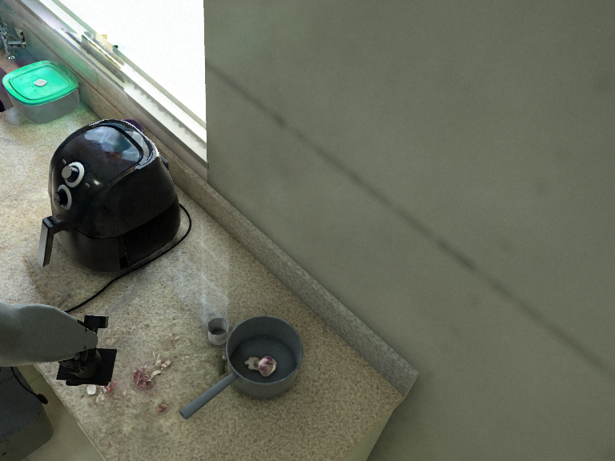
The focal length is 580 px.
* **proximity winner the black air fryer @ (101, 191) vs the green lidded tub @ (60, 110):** the black air fryer
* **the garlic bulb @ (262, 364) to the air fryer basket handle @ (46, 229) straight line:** 2.0 feet
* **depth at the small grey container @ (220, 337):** 4.4 feet
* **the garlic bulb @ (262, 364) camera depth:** 4.4 feet
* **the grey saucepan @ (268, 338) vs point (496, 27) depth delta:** 2.1 feet
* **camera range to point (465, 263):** 3.3 feet
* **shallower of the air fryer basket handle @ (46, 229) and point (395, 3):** point (395, 3)
